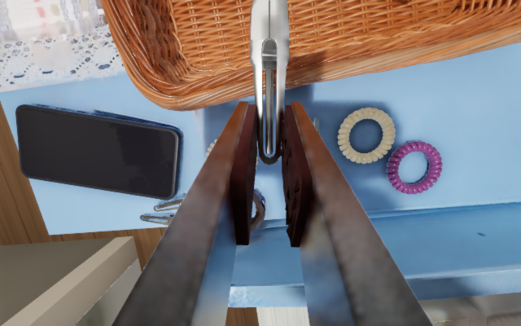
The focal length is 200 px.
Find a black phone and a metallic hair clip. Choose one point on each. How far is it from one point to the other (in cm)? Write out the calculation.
Black phone: pixel (112, 147), depth ≈ 19.6 cm
Metallic hair clip: pixel (273, 27), depth ≈ 6.3 cm
Difference across the image ≈ 15.4 cm
Depth difference = 19.6 − 6.3 = 13.3 cm
Distance = √(difference across the image² + depth difference²) = √(15.4² + 13.3²) = 20.3 cm
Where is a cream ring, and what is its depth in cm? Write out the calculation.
Position in the image: (391, 131)
Edges: (346, 155), (387, 114)
Apparent span = √((387 − 346)² + (155 − 114)²) = 58 px
True span ≈ 5.2 cm
Depth = focal length × true span ÷ apparent span = 200 × 5.2 ÷ 58 = 17.9 cm
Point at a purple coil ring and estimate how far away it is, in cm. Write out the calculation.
Position in the image: (433, 158)
Edges: (396, 149), (432, 186)
Apparent span = √((432 − 396)² + (186 − 149)²) = 52 px
True span ≈ 5.2 cm
Depth = focal length × true span ÷ apparent span = 200 × 5.2 ÷ 52 = 20.0 cm
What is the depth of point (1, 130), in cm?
98.9
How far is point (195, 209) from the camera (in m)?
0.03
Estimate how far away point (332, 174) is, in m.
0.04
